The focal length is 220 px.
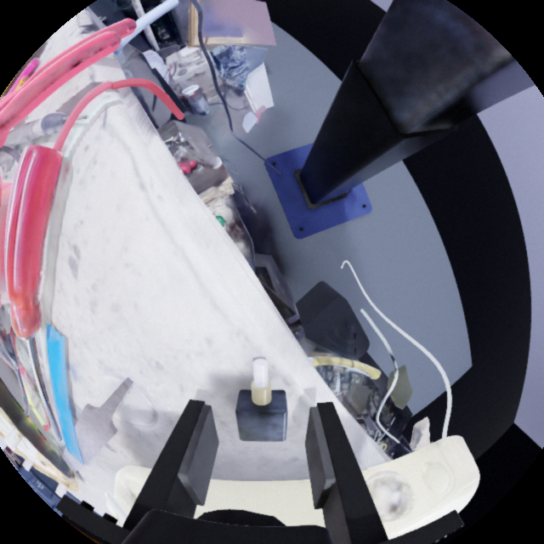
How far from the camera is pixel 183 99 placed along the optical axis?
0.84m

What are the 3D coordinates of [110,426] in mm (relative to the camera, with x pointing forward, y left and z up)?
(96, 109, -104)

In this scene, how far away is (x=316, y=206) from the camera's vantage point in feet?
3.22

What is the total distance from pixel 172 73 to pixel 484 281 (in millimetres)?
2292

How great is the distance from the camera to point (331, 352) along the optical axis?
2.662 ft

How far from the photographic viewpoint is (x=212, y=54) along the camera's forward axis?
2.209 ft

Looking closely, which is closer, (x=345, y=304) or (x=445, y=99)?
(x=445, y=99)

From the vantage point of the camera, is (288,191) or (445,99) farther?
(288,191)

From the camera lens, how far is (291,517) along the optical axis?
0.08 metres

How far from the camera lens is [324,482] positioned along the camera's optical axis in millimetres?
43

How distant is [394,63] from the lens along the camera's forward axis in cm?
16.3

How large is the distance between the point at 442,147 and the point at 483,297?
1.10 metres

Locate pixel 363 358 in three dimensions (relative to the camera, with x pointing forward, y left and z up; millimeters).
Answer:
(989, -455, -429)

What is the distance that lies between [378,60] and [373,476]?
45.6cm

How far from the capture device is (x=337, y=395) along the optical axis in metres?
0.77

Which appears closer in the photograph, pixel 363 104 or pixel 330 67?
pixel 363 104

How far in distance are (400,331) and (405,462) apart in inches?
13.34
